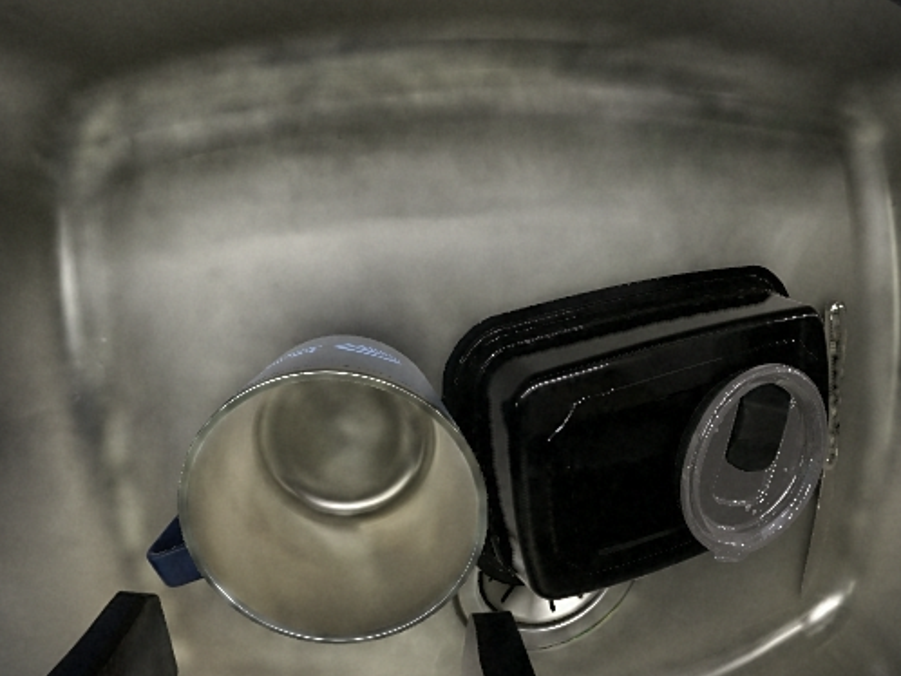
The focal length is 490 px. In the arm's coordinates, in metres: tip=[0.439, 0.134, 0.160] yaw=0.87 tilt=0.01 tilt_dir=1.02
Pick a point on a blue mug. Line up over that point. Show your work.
Blue mug: at (369, 521)
Spot straight below the gripper: (350, 429)
Gap right in the image ≈ 0.008 m
Gap up in the image ≈ -0.042 m
Image right, in the arm's axes = (cos(yaw), sin(yaw)) = (cos(0.87), sin(0.87)) = (0.645, 0.764)
Image up, in the arm's axes = (-sin(yaw), cos(yaw)) = (-0.764, 0.645)
Move = gap right * image right + gap up * image up = 0.008 * (0.645, 0.764) + (-0.042) * (-0.764, 0.645) = (0.037, -0.021) m
New position = tip + move = (0.439, 0.134) + (0.037, -0.021) = (0.476, 0.113) m
Distance to move = sqrt(0.037^2 + (-0.021)^2) = 0.043 m
Lined up already (within 0.02 m)? 0.043 >= 0.02, so no
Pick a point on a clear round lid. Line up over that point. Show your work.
Clear round lid: at (744, 472)
Spot straight below the gripper: (350, 429)
Gap right in the image ≈ 0.179 m
Gap up in the image ≈ -0.019 m
Image right, in the arm's axes = (cos(yaw), sin(yaw)) = (cos(0.87), sin(0.87)) = (0.645, 0.764)
Image up, in the arm's axes = (-sin(yaw), cos(yaw)) = (-0.764, 0.645)
Move = gap right * image right + gap up * image up = 0.179 * (0.645, 0.764) + (-0.019) * (-0.764, 0.645) = (0.130, 0.125) m
New position = tip + move = (0.439, 0.134) + (0.130, 0.125) = (0.569, 0.259) m
Distance to move = sqrt(0.130^2 + 0.125^2) = 0.180 m
Lined up already (within 0.02 m)? 0.180 >= 0.02, so no
